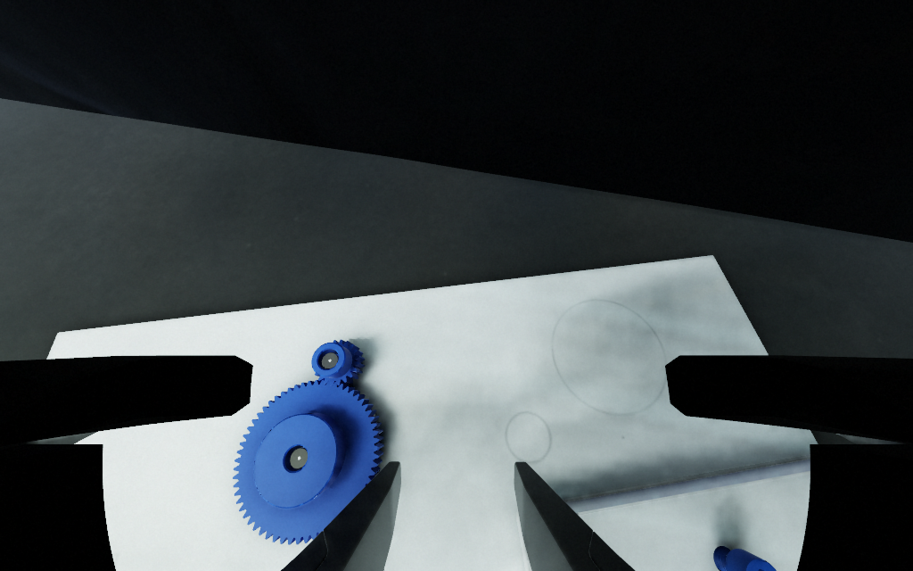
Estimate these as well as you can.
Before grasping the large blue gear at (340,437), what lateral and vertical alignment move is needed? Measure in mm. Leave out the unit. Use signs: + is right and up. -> (-51, 3)
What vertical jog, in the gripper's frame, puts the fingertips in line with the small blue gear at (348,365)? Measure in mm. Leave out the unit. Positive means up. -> 29
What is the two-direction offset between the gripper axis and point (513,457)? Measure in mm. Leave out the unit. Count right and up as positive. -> (26, -14)
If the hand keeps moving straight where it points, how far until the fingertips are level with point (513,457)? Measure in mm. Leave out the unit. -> 28
